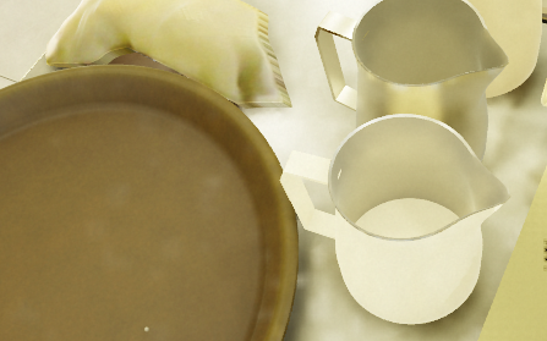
> From the surface at (214, 11), how far is the milk pitcher at (426, 267)?
roughly 11.1 in
> What's the depth of the surface at (214, 10) in this frame?
Its depth is about 20.2 in.
> camera to the milk pitcher at (426, 267) distance pls
12.7 in, roughly.
> Quick one: the surface at (49, 282) or the surface at (536, 215), which is farther out from the camera?
Looks like the surface at (49, 282).
